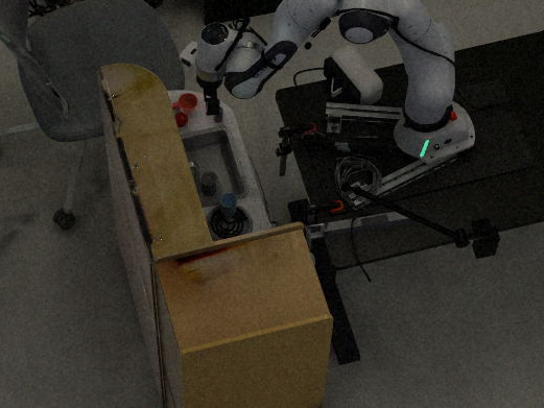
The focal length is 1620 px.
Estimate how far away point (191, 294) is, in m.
3.990
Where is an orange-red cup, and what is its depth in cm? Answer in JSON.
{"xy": [189, 105], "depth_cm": 478.9}
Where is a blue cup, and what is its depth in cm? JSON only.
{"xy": [227, 200], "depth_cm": 458.0}
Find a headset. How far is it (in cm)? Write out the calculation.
Location: (356, 69)
Edges: (331, 96), (369, 64)
Size in pixels = sqrt((369 - 331)^2 + (96 - 64)^2) = 50 px
Physical size ≈ 14.0 cm
Depth = focal length * physical size / size in pixels = 1620 * 14.0 / 50 = 453.6 cm
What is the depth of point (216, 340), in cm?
392.8
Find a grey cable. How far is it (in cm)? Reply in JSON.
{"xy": [358, 162], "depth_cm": 447.9}
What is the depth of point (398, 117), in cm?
453.8
